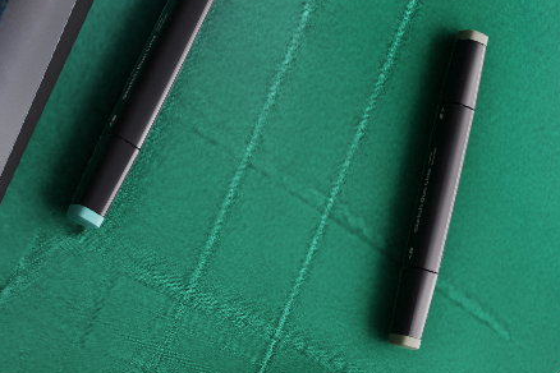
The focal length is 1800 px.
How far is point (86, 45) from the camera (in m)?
0.738
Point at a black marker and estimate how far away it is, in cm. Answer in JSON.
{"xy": [93, 203], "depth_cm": 72.7}
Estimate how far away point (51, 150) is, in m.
0.730
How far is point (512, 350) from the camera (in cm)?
89.3
